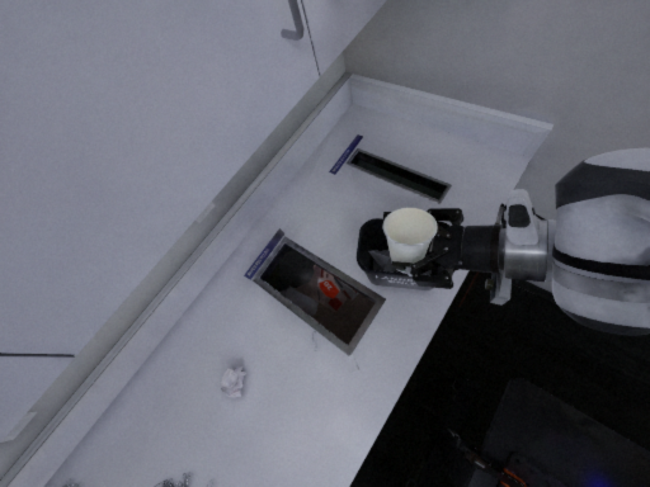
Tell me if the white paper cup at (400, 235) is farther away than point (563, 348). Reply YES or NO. NO
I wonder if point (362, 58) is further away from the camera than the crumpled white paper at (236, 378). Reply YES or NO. YES
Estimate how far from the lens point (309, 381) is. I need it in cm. Estimated at 63.1 cm.
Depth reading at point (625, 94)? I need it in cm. About 52.9 cm.
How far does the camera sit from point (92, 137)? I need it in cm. I'd estimate 19.4 cm.
